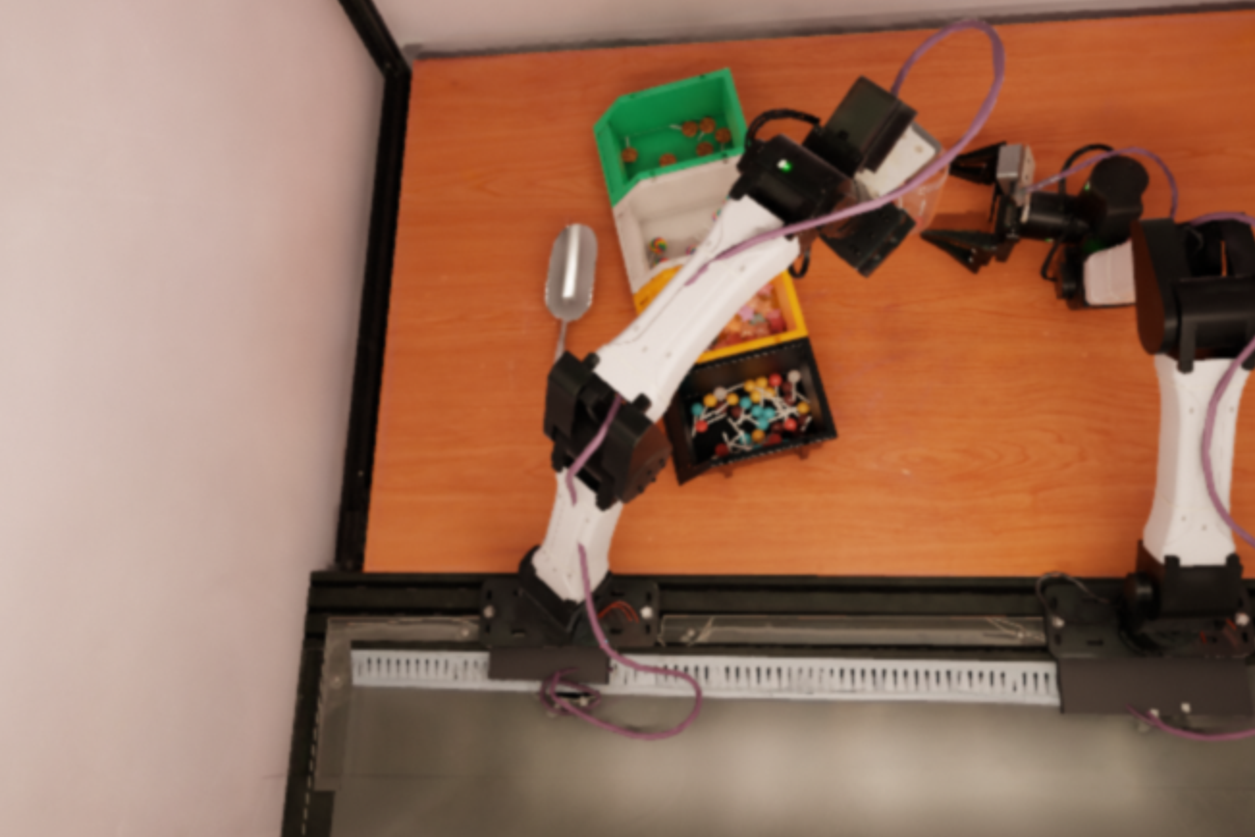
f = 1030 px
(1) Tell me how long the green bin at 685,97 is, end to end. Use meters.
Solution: 0.19
